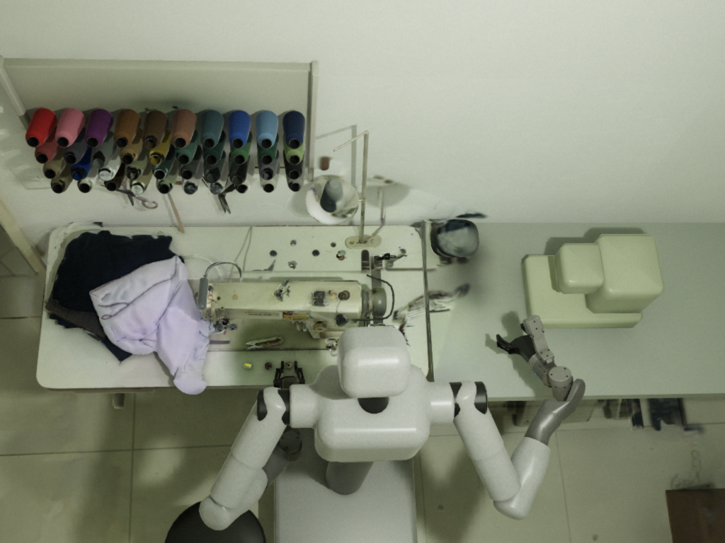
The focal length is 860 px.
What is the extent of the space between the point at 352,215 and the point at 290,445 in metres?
0.648

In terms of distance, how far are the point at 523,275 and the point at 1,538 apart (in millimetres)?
2028

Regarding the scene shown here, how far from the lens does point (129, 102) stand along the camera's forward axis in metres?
1.999

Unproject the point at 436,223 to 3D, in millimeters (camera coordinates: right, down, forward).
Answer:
(229, -148, 2660)

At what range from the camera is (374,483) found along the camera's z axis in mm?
2925

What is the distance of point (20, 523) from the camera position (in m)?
3.042

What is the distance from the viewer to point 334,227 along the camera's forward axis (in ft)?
8.892

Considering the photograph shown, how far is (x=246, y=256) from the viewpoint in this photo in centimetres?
264.9

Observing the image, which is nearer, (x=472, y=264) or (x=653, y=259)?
(x=653, y=259)

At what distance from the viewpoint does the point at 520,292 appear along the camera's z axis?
264.9cm

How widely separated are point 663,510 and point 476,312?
50.13 inches

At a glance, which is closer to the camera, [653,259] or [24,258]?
[653,259]

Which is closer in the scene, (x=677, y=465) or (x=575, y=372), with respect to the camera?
(x=575, y=372)

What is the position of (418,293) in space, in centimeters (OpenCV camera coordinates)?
(17.1, 6.9, 264.7)

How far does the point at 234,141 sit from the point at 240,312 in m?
0.573

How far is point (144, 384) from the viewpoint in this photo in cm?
247.3

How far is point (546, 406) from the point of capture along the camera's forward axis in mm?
2170
